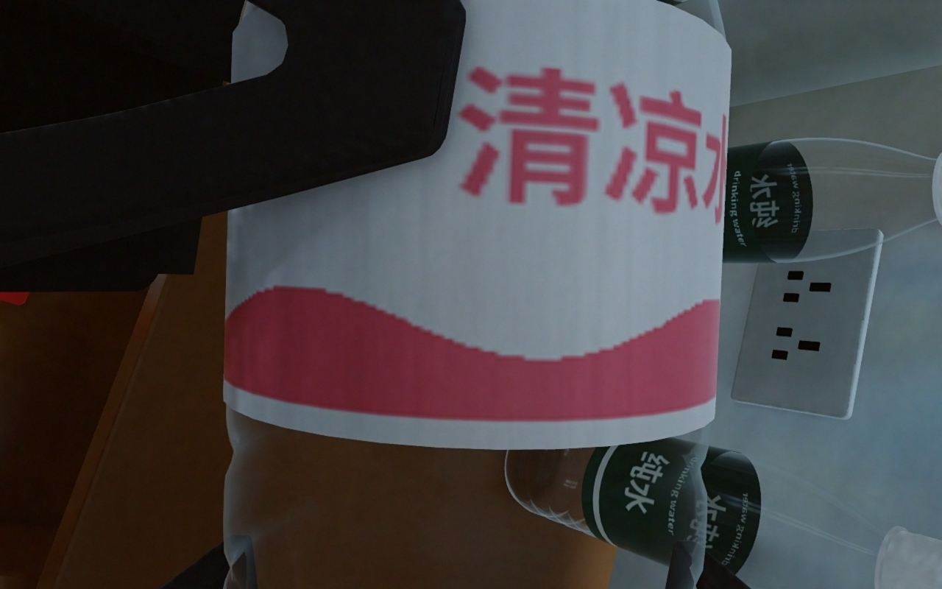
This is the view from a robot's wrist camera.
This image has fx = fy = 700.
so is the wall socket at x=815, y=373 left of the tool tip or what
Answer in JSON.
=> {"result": false}
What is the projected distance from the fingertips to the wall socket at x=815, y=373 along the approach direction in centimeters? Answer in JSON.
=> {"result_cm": 28.7}
